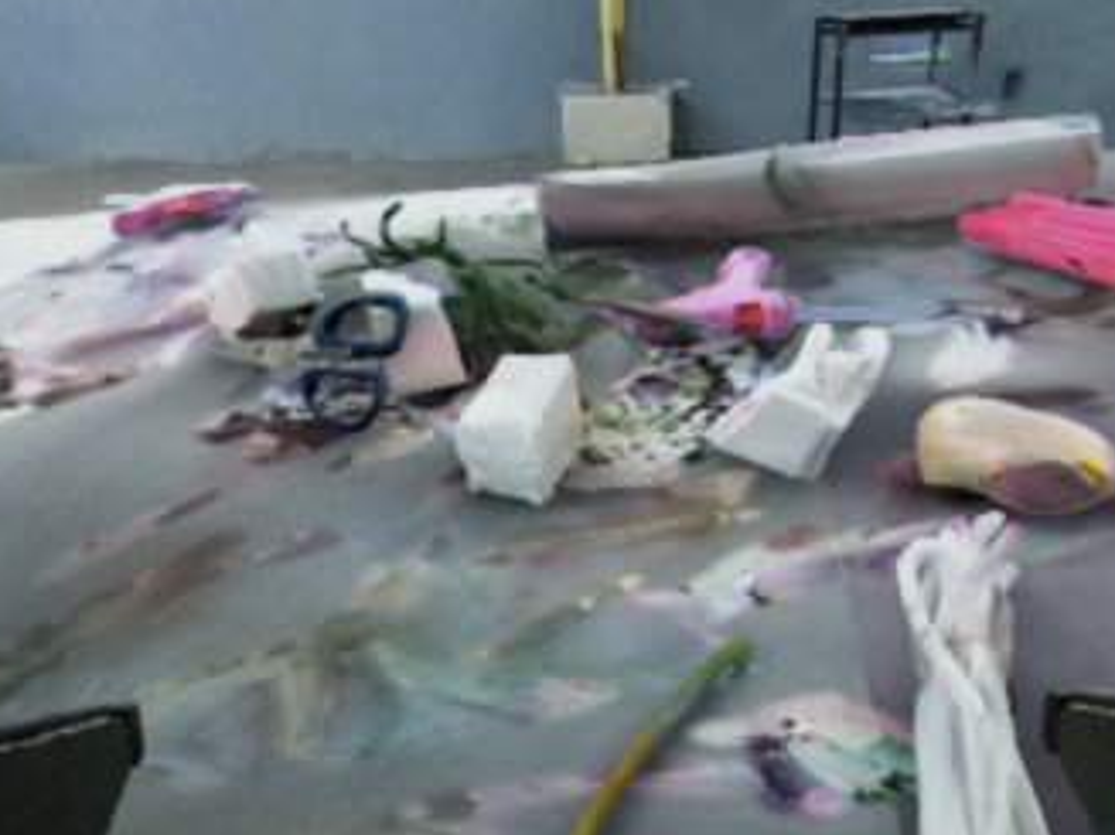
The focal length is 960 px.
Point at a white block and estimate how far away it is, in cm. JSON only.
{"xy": [281, 277], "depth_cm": 59.3}
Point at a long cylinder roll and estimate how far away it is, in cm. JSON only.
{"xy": [840, 178], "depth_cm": 73.5}
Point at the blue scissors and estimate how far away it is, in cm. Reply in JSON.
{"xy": [298, 359], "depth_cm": 55.9}
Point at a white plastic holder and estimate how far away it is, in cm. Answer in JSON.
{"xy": [779, 434], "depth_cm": 43.8}
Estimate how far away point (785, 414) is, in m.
0.427
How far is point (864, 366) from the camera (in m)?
0.484
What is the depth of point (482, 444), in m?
0.438
